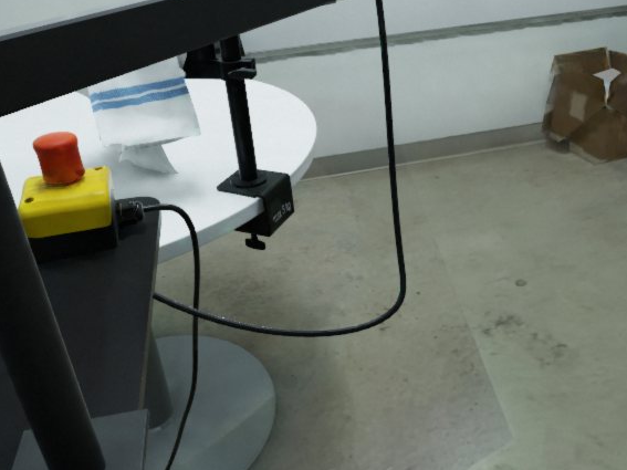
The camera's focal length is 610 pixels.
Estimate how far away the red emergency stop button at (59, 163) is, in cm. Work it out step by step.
Actual size ~ 4.6 cm
Endpoints: (52, 132), (64, 182)
Apparent size = sqrt((64 - 52)**2 + (182 - 132)**2) = 51 px
Depth = focal length * actual size / apparent size = 610 * 4.6 / 51 = 55.0 cm
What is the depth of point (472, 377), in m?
1.510
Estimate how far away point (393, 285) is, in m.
1.865
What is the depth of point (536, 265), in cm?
190.7
